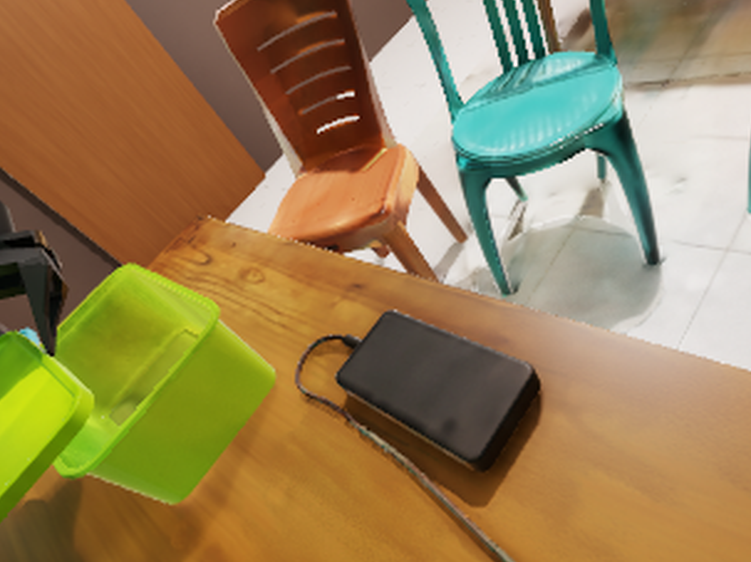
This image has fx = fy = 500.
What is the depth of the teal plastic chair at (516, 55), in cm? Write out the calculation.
Actual size ≈ 39.8 cm
Opposite edges: (436, 71), (609, 38)
Size in pixels = √((609 − 436)² + (71 − 38)²) = 176 px
Depth = focal length × actual size ÷ size in pixels = 500 × 39.8 ÷ 176 = 113.1 cm
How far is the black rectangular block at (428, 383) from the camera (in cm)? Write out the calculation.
Actual size ≈ 7.8 cm
Opposite edges: (402, 427), (458, 336)
Size in pixels = √((458 − 402)² + (427 − 336)²) = 107 px
Depth = focal length × actual size ÷ size in pixels = 500 × 7.8 ÷ 107 = 36.4 cm
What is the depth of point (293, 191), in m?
1.399
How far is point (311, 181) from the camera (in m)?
1.400
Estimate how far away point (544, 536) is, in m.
0.284
